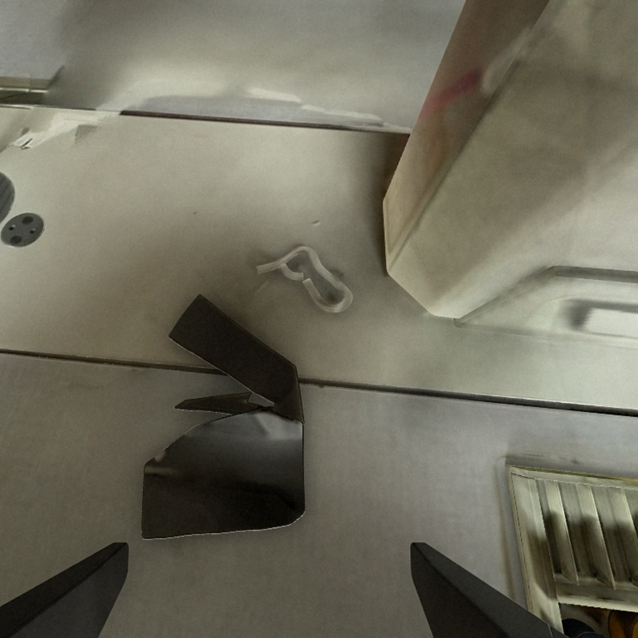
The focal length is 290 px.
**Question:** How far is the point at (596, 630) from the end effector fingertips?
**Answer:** The gap is 5.3 inches.

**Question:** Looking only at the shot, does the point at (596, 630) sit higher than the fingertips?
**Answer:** No.

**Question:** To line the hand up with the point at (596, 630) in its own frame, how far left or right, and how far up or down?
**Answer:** The in-plane displacement from the gripper axis to the point at (596, 630) amounts to 4.9 inches to the right and 1.8 inches down.

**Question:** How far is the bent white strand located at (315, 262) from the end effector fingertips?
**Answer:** The gap is 5.3 inches.

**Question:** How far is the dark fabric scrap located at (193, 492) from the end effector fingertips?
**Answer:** The gap is 2.2 inches.

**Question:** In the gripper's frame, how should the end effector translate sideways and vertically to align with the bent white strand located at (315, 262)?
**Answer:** It's 0.8 inches to the right and 4.4 inches up in the gripper's frame.

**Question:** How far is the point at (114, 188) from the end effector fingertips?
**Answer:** The gap is 8.8 inches.

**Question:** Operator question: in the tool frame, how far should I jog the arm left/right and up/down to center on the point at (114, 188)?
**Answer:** The in-plane displacement from the gripper axis to the point at (114, 188) amounts to 4.4 inches to the left and 6.6 inches up.

